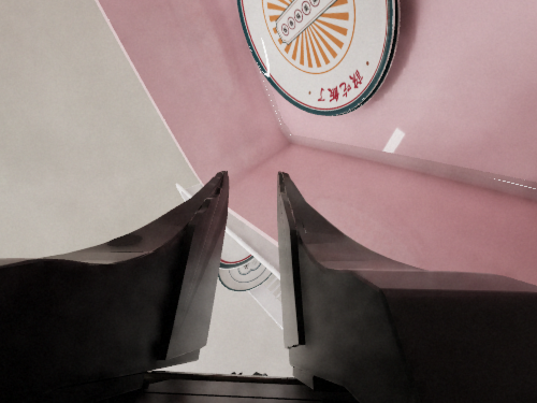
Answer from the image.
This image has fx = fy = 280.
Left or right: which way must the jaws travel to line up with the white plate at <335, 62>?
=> right
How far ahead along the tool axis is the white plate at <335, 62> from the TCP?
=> 0.15 meters
